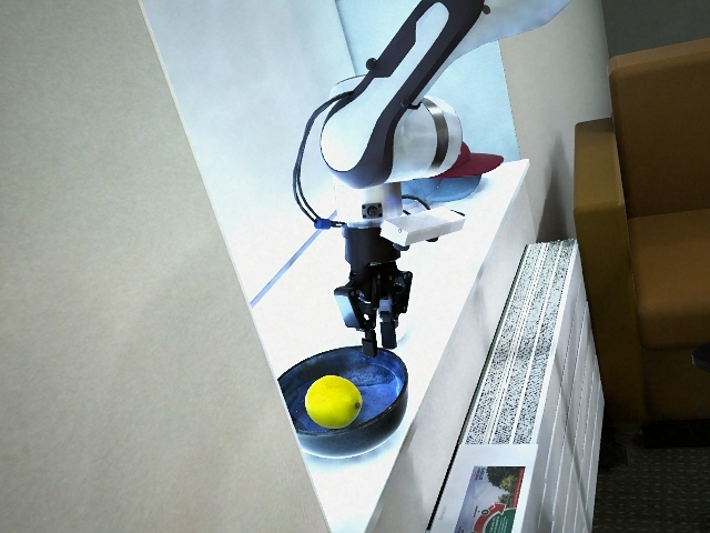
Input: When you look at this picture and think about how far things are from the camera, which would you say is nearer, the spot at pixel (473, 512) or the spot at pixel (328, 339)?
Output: The spot at pixel (473, 512)
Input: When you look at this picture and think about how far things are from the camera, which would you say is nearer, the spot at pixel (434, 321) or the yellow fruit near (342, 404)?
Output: The yellow fruit near (342, 404)
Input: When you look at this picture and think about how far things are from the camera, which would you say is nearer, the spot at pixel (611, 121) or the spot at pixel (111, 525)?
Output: The spot at pixel (111, 525)
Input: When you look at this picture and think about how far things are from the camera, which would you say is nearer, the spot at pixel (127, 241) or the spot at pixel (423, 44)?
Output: The spot at pixel (127, 241)
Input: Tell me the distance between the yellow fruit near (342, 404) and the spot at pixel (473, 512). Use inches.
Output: 10.0 inches
